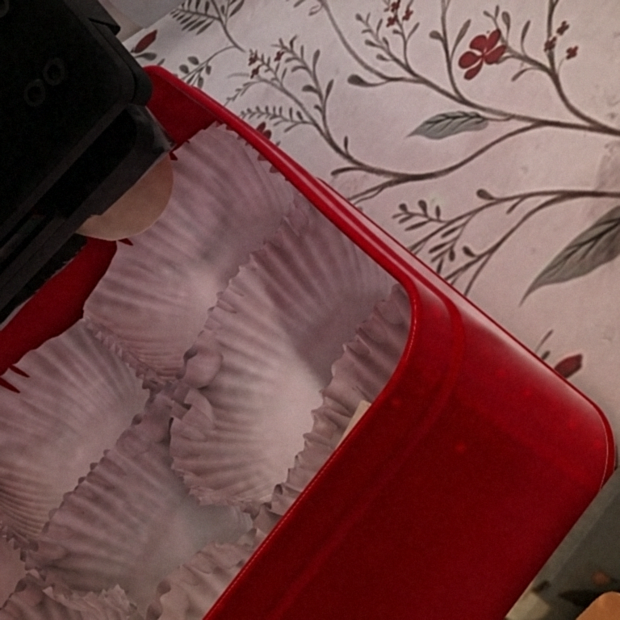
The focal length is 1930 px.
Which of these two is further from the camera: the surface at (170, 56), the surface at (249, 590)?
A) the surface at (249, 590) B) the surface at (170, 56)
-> B) the surface at (170, 56)
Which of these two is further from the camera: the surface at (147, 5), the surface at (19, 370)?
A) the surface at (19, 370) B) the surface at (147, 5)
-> B) the surface at (147, 5)
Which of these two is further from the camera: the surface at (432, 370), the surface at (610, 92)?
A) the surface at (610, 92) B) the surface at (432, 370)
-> A) the surface at (610, 92)
